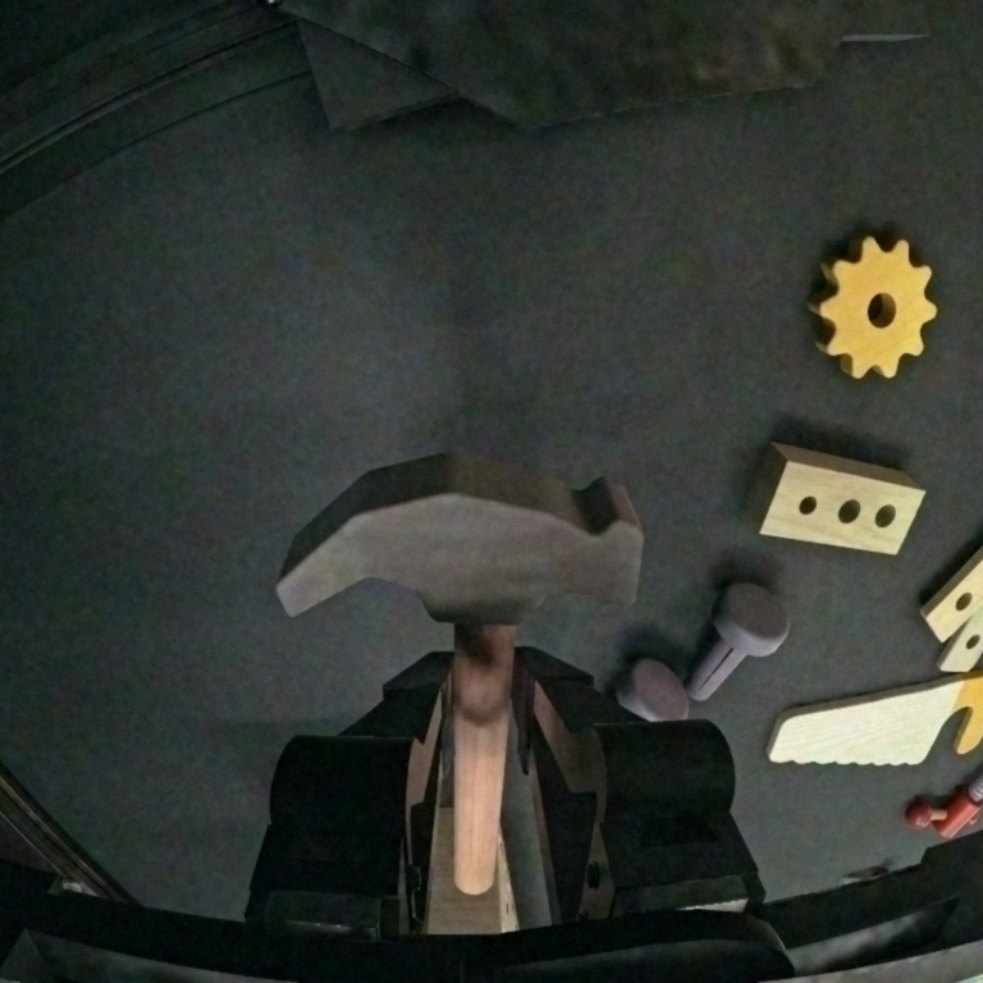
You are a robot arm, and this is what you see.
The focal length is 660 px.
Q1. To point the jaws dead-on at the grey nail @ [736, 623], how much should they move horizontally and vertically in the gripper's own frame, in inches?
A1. 4.0 right; 0.9 down

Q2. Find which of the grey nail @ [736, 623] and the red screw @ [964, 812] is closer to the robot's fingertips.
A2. grey nail

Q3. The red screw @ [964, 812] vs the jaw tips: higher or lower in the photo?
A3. lower

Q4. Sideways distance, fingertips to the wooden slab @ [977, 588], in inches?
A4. 9.6 right

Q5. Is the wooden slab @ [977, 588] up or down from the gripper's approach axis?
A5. down

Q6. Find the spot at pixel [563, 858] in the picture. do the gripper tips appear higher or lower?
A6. higher

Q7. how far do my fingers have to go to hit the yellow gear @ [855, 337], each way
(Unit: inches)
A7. 5.3 right; 3.4 up; 2.4 forward

